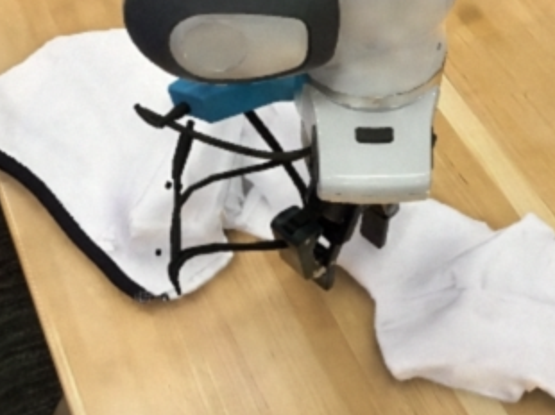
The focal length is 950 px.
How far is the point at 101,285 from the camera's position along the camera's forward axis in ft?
2.45

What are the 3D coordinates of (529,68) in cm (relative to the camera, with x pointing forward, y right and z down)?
(90.5, 23.4, -12.9)

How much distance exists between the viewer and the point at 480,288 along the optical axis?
70.2 centimetres

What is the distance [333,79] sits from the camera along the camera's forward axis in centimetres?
53.1

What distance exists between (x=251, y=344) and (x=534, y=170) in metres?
0.30

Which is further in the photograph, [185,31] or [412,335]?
[412,335]

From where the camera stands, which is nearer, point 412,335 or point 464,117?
point 412,335

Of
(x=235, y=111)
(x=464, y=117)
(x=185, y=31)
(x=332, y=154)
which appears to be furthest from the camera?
(x=464, y=117)

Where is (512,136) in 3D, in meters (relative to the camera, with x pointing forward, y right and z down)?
(0.853, 0.207, -0.062)

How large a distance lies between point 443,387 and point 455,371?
2.0cm

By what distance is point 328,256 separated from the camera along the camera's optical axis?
0.67 metres

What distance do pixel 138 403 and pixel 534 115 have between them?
0.44 m

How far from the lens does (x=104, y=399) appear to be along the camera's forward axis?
0.69 m

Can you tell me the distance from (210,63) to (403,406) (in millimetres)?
321

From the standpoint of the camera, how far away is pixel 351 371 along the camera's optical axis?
70.7cm

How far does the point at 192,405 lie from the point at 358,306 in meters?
0.15

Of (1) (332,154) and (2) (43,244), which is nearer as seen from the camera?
(1) (332,154)

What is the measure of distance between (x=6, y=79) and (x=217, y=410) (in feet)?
1.27

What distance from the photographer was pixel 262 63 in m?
0.49

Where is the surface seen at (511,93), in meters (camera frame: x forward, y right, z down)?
(0.885, 0.213, -0.104)

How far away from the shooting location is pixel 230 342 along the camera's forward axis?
719 millimetres

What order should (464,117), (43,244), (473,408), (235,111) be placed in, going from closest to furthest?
(235,111) → (473,408) → (43,244) → (464,117)

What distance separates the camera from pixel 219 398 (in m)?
0.69
